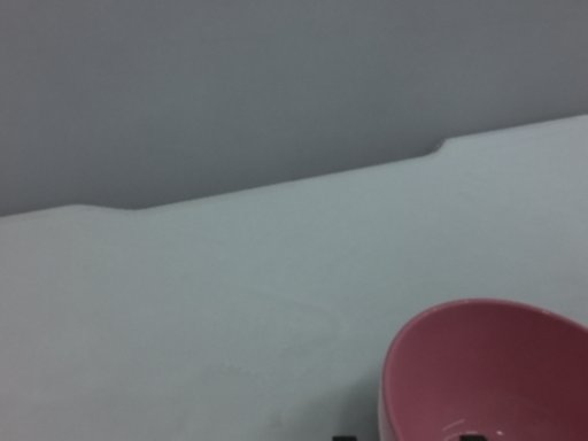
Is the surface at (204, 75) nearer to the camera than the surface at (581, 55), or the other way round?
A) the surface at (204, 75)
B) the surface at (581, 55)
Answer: A) the surface at (204, 75)
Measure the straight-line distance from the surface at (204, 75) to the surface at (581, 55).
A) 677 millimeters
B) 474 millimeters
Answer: B) 474 millimeters
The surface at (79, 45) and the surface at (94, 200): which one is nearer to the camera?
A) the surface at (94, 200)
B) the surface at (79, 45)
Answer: B) the surface at (79, 45)
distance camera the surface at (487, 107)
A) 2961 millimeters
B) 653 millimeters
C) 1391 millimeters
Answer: B) 653 millimeters
